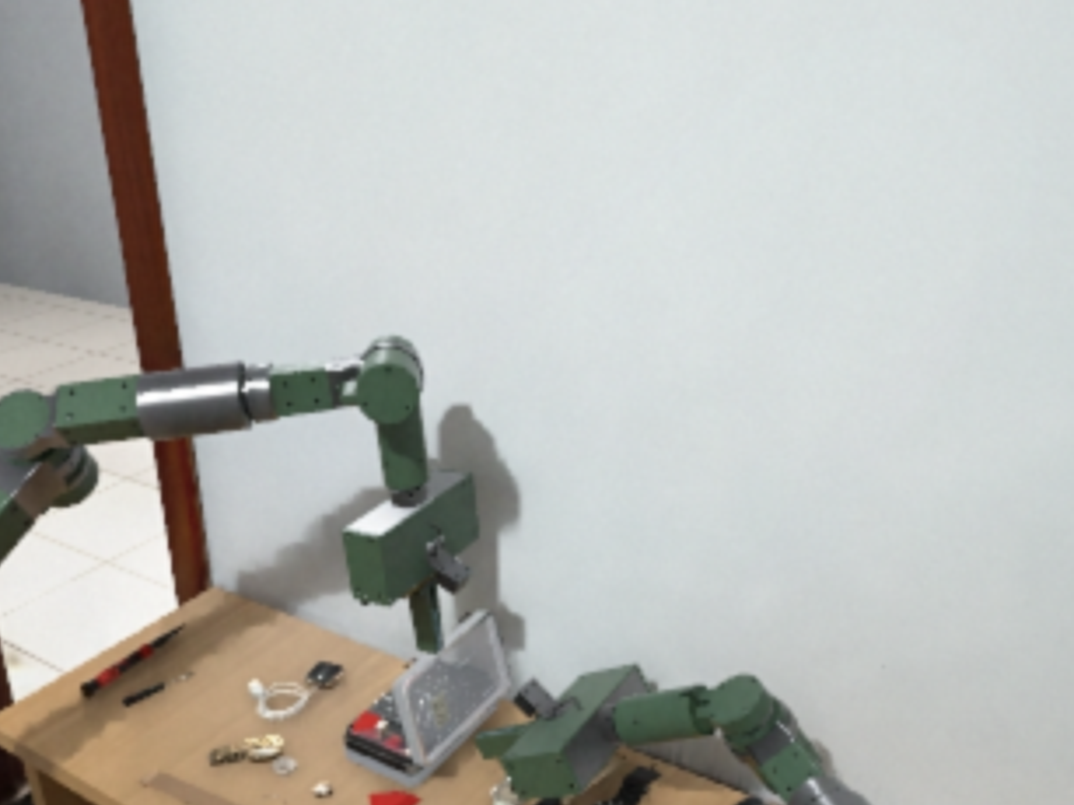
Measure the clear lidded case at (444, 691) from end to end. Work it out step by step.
Physical span ≈ 19.0 cm
Edge pixels: (367, 769), (499, 637)
Span in pixels = √((499 - 367)² + (769 - 637)²) = 187 px
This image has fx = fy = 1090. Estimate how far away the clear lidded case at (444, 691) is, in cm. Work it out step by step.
Depth = focal length · physical span / span in pixels = 1090 · 19.0 / 187 = 110.7 cm
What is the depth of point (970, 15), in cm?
71.3
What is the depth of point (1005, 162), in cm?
73.1
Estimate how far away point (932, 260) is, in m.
0.781
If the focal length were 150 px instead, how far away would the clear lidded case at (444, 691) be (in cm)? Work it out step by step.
Depth = focal length · physical span / span in pixels = 150 · 19.0 / 187 = 15.2 cm
